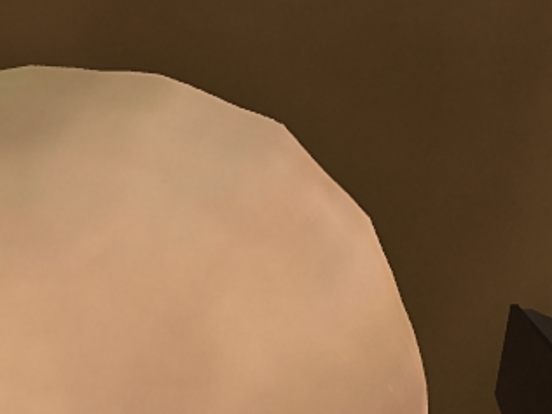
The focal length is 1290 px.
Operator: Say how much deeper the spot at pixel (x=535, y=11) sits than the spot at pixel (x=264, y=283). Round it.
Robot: Roughly 5 cm.
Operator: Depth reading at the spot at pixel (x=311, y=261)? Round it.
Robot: Roughly 10 cm.
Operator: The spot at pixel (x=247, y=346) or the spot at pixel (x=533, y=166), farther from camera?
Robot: The spot at pixel (x=533, y=166).
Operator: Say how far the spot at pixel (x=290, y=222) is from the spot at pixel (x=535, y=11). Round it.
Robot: Roughly 6 cm.
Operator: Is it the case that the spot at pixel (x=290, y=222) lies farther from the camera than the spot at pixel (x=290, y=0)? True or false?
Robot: False.
